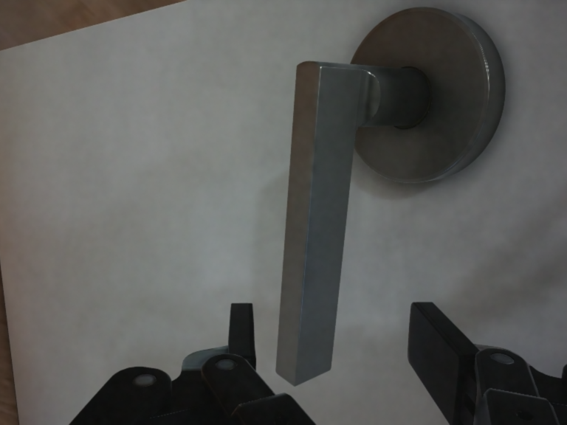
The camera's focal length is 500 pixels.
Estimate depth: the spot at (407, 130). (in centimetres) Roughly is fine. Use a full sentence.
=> The z-distance from the camera to the spot at (407, 130) is 20 centimetres.
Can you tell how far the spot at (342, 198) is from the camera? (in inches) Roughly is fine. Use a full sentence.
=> From where the picture was taken, the spot at (342, 198) is about 7 inches away.
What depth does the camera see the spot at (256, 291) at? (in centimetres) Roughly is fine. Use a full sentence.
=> The spot at (256, 291) is at a depth of 31 centimetres.
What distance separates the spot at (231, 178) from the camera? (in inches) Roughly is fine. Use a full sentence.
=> The camera sees the spot at (231, 178) at a depth of 12 inches.
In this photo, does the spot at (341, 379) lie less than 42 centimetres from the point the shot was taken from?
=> Yep
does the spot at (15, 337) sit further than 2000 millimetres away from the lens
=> Nope
